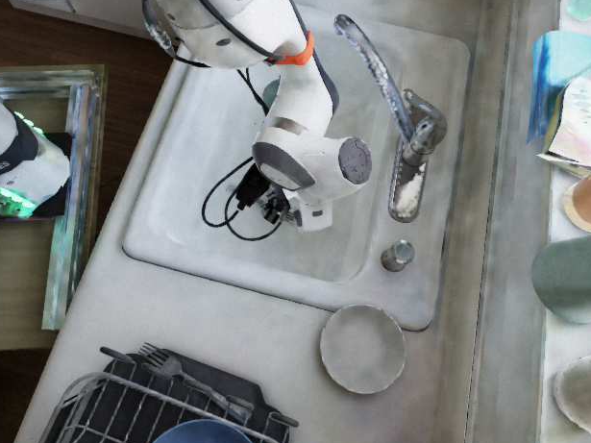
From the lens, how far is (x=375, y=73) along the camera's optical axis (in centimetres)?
66.4

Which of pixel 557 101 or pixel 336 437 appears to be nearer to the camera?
pixel 557 101

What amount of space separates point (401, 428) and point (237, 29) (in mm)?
600

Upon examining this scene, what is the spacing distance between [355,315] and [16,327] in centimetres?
62.0

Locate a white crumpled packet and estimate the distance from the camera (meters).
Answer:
(577, 109), 0.471 meters

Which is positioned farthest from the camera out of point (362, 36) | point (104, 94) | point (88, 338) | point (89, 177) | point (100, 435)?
point (104, 94)

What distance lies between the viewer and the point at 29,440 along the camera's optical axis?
560 mm

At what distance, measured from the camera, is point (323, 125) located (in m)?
0.603

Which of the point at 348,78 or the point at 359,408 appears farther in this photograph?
the point at 348,78

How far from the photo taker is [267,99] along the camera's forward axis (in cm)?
90.8

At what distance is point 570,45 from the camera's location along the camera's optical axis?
0.528m

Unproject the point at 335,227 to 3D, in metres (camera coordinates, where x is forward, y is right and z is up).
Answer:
(0.900, 0.092, -0.015)

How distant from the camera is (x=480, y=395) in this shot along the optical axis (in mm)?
536

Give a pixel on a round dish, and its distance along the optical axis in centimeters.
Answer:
(363, 346), 63.5 centimeters

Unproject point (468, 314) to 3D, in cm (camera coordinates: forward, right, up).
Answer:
(61.1, 27.1, -14.7)

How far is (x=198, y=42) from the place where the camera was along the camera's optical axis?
0.382 metres

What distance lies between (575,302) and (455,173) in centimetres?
42.2

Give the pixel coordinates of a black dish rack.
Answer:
(128, 408)

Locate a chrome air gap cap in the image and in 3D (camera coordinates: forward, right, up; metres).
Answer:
(394, 255), at (0.632, 0.160, -0.056)

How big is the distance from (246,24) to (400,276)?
0.474 m

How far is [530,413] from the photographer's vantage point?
38.7 cm
